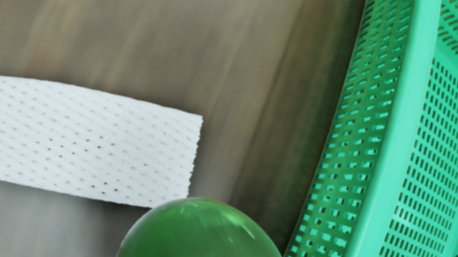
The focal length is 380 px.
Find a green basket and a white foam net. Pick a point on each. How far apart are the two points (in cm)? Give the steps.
Green basket: pixel (374, 219), depth ≈ 14.4 cm
White foam net: pixel (25, 106), depth ≈ 19.1 cm
Gap in the image plane ≈ 17.7 cm
Depth gap = 19.1 - 14.4 = 4.7 cm
Straight-line distance = sqrt(gap in the image plane^2 + depth gap^2) = sqrt(17.7^2 + 4.7^2) = 18.3 cm
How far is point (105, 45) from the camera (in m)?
0.210
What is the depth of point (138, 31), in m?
0.214
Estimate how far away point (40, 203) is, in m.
0.208
